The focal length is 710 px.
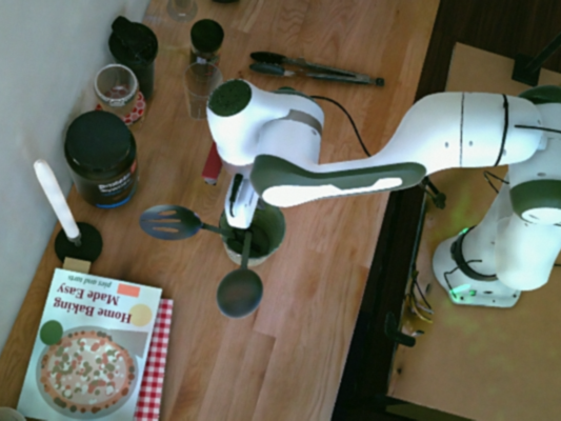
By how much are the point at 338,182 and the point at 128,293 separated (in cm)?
56.4

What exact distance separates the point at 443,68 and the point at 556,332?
1373 mm

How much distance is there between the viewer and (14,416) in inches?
49.05

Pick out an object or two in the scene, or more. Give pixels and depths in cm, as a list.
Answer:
- red checked book [160,334]: 138.5 cm
- ladle [242,299]: 119.2 cm
- black slotted spoon [193,219]: 123.8 cm
- clear jar [115,80]: 141.2 cm

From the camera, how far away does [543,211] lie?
1.027m

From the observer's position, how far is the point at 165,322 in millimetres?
1393

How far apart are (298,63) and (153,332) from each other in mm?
687

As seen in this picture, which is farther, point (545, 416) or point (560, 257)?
point (560, 257)

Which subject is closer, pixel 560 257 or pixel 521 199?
pixel 521 199

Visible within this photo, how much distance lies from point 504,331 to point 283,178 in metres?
0.889

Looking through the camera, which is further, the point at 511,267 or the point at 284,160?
the point at 511,267

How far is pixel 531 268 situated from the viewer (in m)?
1.302

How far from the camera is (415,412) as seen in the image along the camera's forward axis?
7.209 ft

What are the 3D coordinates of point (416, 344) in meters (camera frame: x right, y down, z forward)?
(0.312, 0.309, 1.624)

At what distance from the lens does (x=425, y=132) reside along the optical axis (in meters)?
1.003

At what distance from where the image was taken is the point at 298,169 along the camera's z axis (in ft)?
3.370

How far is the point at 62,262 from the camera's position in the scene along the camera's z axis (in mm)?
1416

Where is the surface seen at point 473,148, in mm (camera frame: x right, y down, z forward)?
(272, -87, 998)
